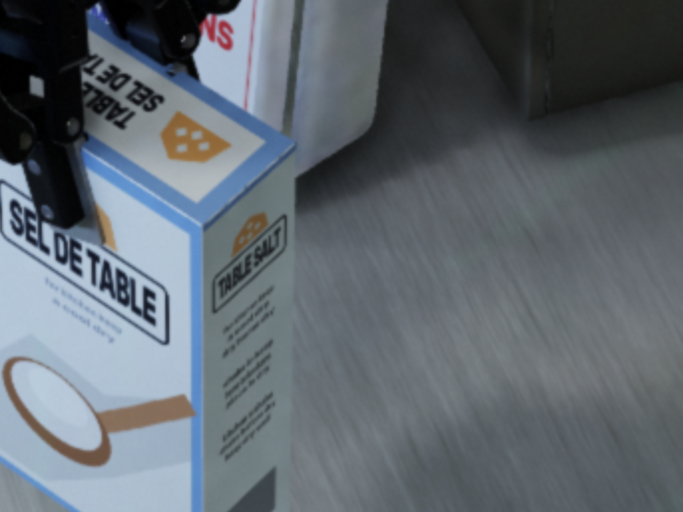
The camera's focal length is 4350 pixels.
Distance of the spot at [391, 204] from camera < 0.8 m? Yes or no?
no
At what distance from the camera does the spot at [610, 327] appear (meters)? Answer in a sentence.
The depth is 1.56 m.
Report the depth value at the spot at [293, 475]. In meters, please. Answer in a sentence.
I'd say 1.51 m.
